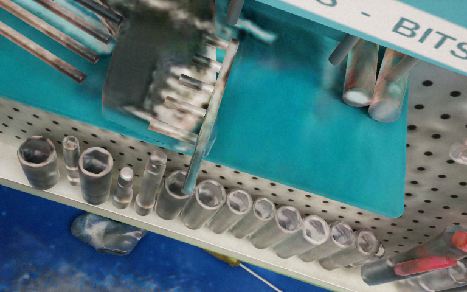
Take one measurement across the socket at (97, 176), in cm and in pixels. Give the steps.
True size ≈ 2.4 cm
Endpoints: (79, 176), (111, 176)
Size in the image = 111 - 79 = 32 px
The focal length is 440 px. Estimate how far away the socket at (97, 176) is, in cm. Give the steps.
Depth = focal length * true size / size in the image = 440 * 2.4 / 32 = 33.0 cm
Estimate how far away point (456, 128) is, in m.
0.23
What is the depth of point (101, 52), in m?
0.16
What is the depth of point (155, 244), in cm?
54.5
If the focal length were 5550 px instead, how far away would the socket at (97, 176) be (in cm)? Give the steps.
Depth = focal length * true size / size in the image = 5550 * 2.4 / 32 = 416.2 cm
